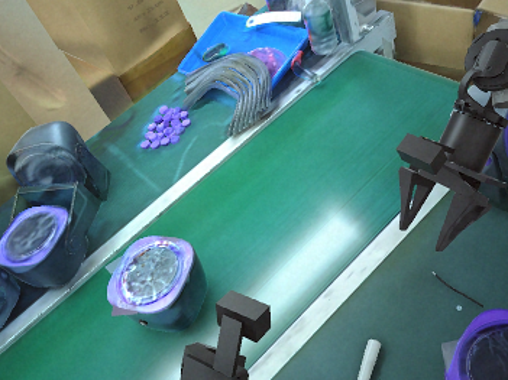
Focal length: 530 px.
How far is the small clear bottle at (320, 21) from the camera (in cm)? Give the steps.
Physical span ~ 6.6 cm
Endpoints: (305, 25), (332, 19)
Apparent span = sqrt((332 - 305)**2 + (25 - 19)**2) = 28 px
Depth = focal length * physical span / apparent span = 530 * 6.6 / 28 = 124.9 cm
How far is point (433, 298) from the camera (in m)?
0.815
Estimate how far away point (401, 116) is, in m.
1.110
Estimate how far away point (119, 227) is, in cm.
112.3
